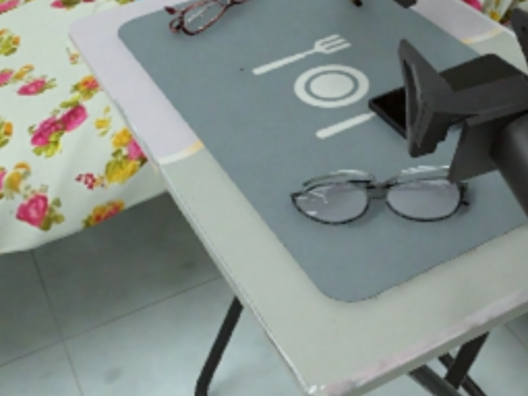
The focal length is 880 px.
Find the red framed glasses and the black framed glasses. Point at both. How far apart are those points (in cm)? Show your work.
Red framed glasses: at (201, 9), depth ~ 96.8 cm
Black framed glasses: at (348, 198), depth ~ 71.0 cm
Gap across the image ~ 23.6 cm
Depth gap = 96.8 - 71.0 = 25.8 cm
Straight-line distance = sqrt(gap across the image**2 + depth gap**2) = sqrt(23.6**2 + 25.8**2) = 35.0 cm
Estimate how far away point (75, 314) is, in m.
1.420
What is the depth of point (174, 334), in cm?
137.6
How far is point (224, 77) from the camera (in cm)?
89.0
